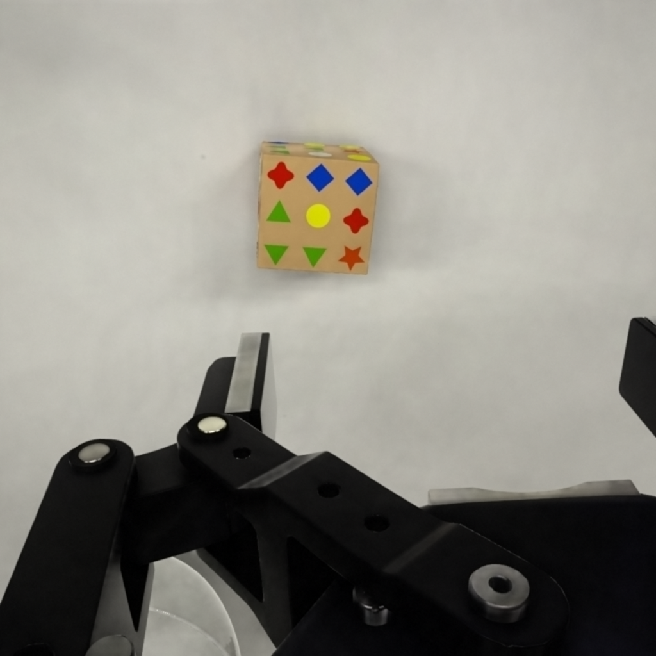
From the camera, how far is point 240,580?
105 mm
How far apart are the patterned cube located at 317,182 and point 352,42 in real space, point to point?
84 mm
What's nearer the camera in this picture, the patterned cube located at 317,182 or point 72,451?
point 72,451
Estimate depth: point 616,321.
394 mm
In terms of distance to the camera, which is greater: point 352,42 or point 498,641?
point 352,42
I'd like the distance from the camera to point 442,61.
327 mm
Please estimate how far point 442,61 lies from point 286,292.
147 mm
